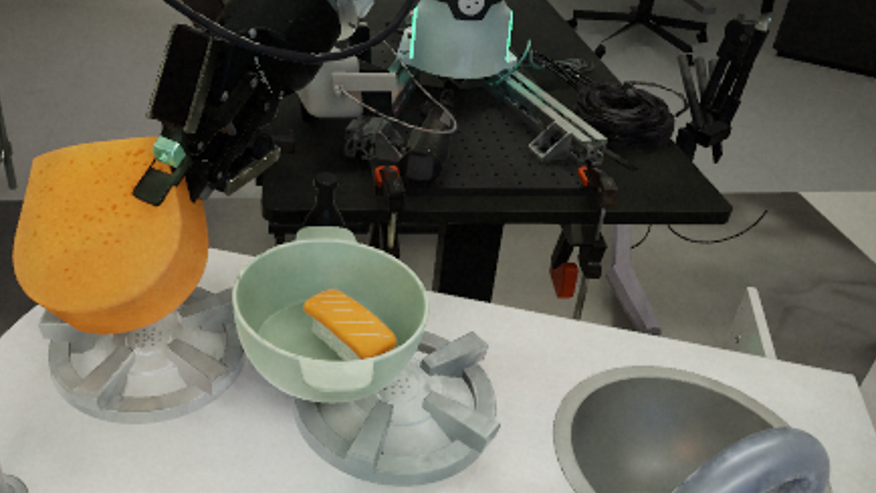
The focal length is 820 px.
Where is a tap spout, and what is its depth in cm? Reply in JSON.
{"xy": [788, 453], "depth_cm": 30.1}
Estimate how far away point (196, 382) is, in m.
0.522
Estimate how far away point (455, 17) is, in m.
1.159
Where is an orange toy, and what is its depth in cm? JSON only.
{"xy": [344, 324], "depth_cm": 49.4}
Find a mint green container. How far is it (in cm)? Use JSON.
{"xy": [269, 300], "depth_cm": 53.9}
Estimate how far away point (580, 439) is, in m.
0.552
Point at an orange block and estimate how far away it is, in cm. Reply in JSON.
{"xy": [93, 239], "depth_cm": 49.2}
